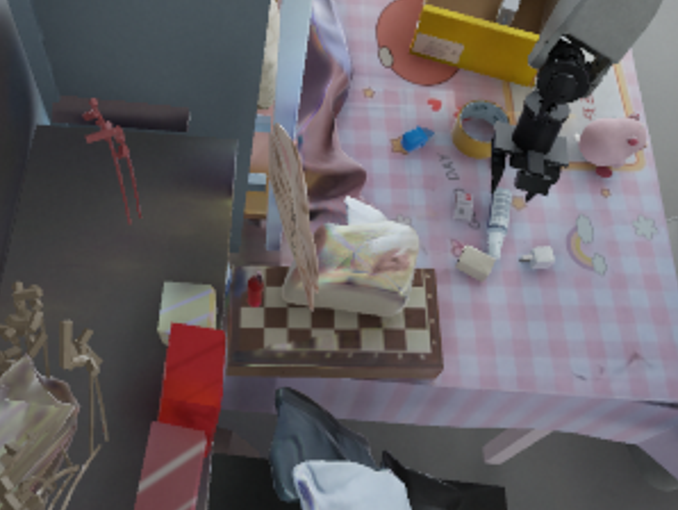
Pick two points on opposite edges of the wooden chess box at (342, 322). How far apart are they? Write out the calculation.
Real size: about 28.9 cm
Edge pixels: (227, 321), (439, 324)
Size in pixels = sqrt((439 - 227)^2 + (324 - 321)^2) = 212 px
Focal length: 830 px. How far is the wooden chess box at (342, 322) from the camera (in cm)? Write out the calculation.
Depth = focal length * real size / size in pixels = 830 * 28.9 / 212 = 113.1 cm
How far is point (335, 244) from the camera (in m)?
1.107
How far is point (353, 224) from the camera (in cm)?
114.0
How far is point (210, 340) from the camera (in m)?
0.783
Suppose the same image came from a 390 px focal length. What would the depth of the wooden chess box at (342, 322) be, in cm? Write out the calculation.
Depth = focal length * real size / size in pixels = 390 * 28.9 / 212 = 53.2 cm
